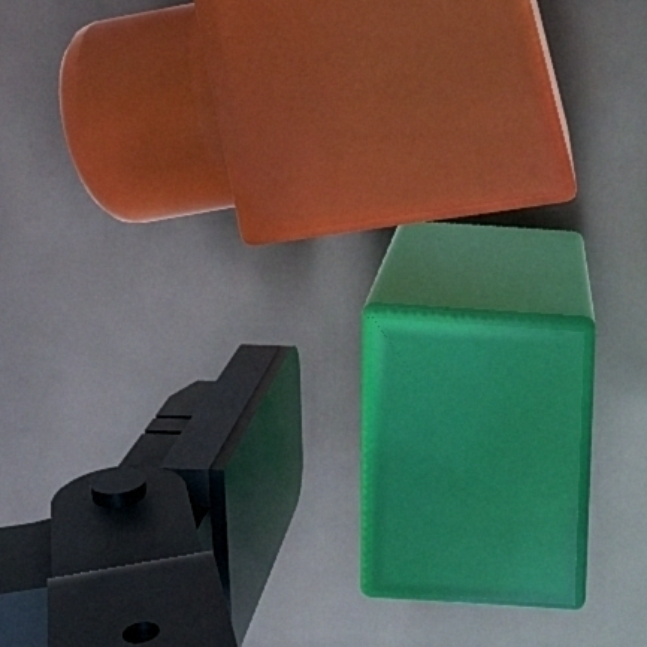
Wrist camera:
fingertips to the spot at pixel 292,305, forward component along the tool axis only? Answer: 3.0 centimeters.
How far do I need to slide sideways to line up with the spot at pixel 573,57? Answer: 1.0 centimeters to the right.
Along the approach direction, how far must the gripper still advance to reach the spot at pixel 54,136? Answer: 3.1 centimeters.
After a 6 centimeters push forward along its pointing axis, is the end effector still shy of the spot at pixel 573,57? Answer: No.
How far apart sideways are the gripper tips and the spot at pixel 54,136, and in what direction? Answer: 6.6 centimeters to the left.
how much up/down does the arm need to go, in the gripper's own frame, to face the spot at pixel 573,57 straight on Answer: 4.4 centimeters up.
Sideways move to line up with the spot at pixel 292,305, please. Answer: 3.2 centimeters to the left.
